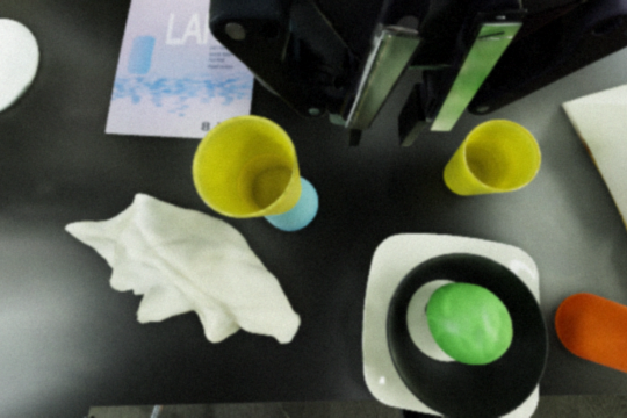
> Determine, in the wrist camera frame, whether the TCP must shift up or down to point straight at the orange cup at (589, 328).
down
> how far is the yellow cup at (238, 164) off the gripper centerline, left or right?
left: 11.9cm
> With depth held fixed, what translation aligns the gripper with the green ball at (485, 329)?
right: 11.2cm, then down: 15.3cm
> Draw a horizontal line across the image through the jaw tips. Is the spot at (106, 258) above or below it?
below
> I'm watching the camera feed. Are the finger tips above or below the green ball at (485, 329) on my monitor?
above
